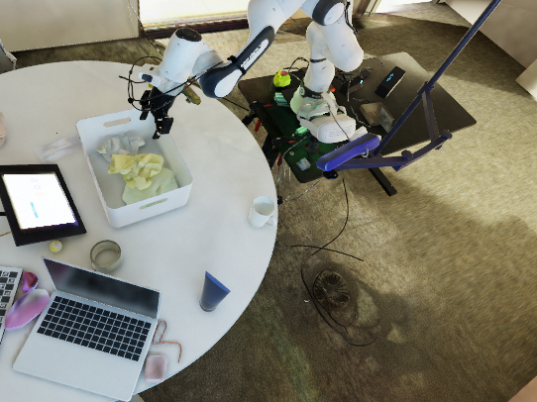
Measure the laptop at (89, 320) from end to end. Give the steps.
Actual size ≈ 31.1 cm
Opposite edges: (71, 386), (103, 273)
Apparent size = √((103 − 71)² + (386 − 273)²) = 117 px
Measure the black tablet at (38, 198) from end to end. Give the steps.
Actual size ≈ 21.6 cm
Opposite edges: (4, 210), (68, 189)
Apparent size = √((68 − 4)² + (210 − 189)²) = 67 px
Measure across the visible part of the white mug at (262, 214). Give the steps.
Actual size ≈ 10.7 cm
Opposite edges: (261, 196), (263, 225)
Apparent size = √((263 − 261)² + (225 − 196)²) = 29 px
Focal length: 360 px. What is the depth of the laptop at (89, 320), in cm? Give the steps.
Distance from the camera = focal length × actual size / apparent size = 360 × 31.1 / 117 = 95.7 cm
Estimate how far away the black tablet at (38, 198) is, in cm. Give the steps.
Distance from the camera = focal length × actual size / apparent size = 360 × 21.6 / 67 = 116.1 cm
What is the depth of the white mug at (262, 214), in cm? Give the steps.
Distance from the camera = focal length × actual size / apparent size = 360 × 10.7 / 29 = 132.8 cm
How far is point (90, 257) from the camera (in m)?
1.10
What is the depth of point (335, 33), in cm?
124.6
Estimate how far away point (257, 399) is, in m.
1.65
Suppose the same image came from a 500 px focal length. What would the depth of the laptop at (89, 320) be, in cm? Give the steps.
Distance from the camera = focal length × actual size / apparent size = 500 × 31.1 / 117 = 132.9 cm
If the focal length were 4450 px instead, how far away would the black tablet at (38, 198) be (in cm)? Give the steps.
Distance from the camera = focal length × actual size / apparent size = 4450 × 21.6 / 67 = 1434.6 cm
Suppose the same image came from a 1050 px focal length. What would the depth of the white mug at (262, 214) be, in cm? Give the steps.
Distance from the camera = focal length × actual size / apparent size = 1050 × 10.7 / 29 = 387.4 cm
